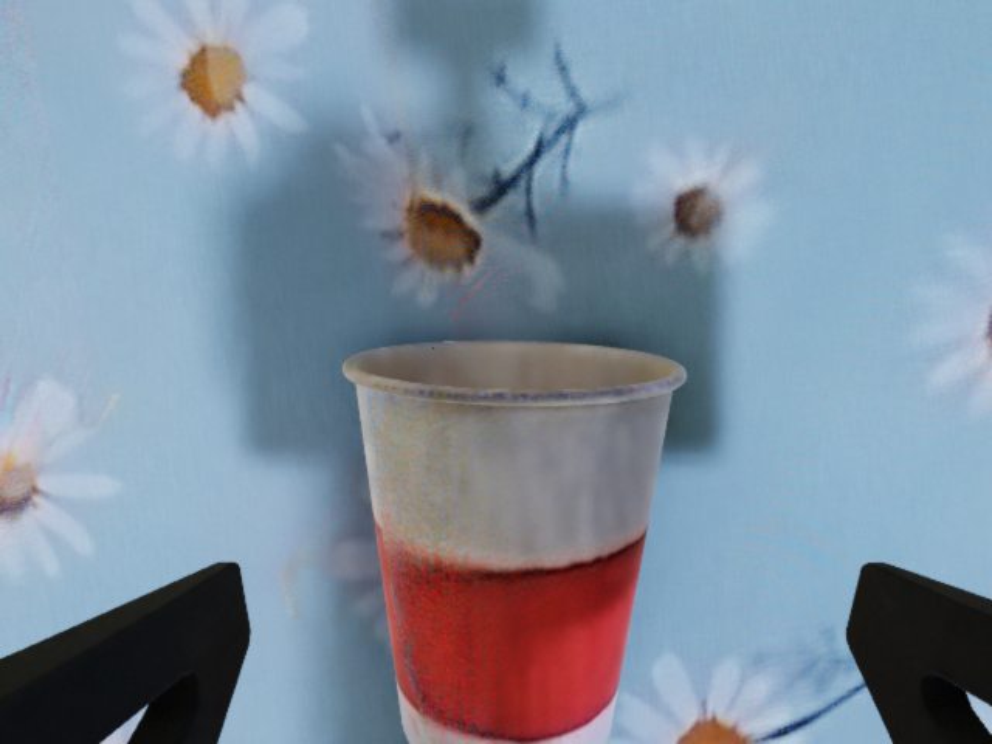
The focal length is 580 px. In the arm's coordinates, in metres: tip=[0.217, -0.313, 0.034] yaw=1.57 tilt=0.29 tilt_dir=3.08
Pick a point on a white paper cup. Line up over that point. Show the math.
White paper cup: pixel (475, 475)
Where the gripper would land: (535, 544)
Offset right in the image ≈ -0.011 m
Offset up in the image ≈ 0.014 m
Image right, in the arm's axes = (cos(yaw), sin(yaw)) = (cos(1.57), sin(1.57)) = (0.001, 1.000)
Image up, in the arm's axes = (-sin(yaw), cos(yaw)) = (-1.000, 0.001)
Move = offset right × image right + offset up × image up = -0.011 × (0.001, 1.000) + 0.014 × (-1.000, 0.001) = (-0.014, -0.011) m
Goal = tip + move = (0.217, -0.313) + (-0.014, -0.011) = (0.203, -0.324) m
Length of the move = √((-0.014)² + (-0.011)²) = 0.018 m
Lined up to begin with (within 0.02 m)? 0.018 < 0.02, so yes
